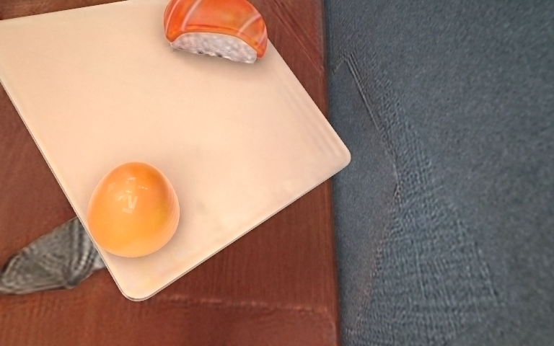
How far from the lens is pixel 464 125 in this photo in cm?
20.2

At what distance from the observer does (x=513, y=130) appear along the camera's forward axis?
17.2cm

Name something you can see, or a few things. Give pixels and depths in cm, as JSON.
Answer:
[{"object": "rounded cone", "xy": [131, 189], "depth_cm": 10.7}]

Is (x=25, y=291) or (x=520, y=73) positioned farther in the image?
(x=25, y=291)

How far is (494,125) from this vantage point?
183 mm

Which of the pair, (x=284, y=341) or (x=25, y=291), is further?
(x=284, y=341)

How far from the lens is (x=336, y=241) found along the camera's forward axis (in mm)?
317

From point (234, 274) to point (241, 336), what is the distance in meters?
0.044

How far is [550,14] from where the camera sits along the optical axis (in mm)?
165

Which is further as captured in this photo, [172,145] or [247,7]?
[247,7]

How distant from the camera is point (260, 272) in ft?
0.854

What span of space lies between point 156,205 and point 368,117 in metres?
0.236

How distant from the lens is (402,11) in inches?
11.19

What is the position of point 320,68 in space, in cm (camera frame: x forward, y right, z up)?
(37.6, 5.0, 12.0)

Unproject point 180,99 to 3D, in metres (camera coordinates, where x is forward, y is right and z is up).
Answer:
(0.177, -0.052, 0.039)

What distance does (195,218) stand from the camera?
0.155 metres

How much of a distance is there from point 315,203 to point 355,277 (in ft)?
0.237
